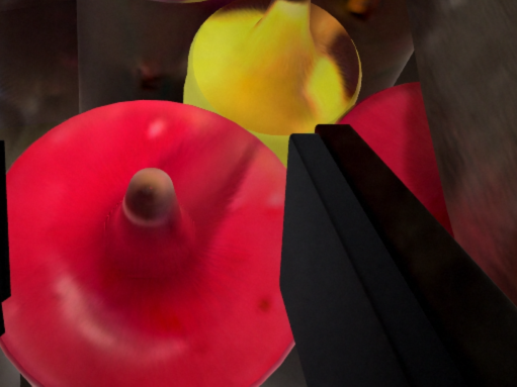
The point at (263,347) appears at a camera distance of 129 mm.
In the gripper frame, the vertical correction needed to align with the point at (260,343) is 37 mm down.
To bring the jaws onto the point at (263,347) vertically in the wrist view, the gripper should travel 37 mm down.
To aim the arm at the point at (428,94), jog it 36 mm to the right and 9 mm up.
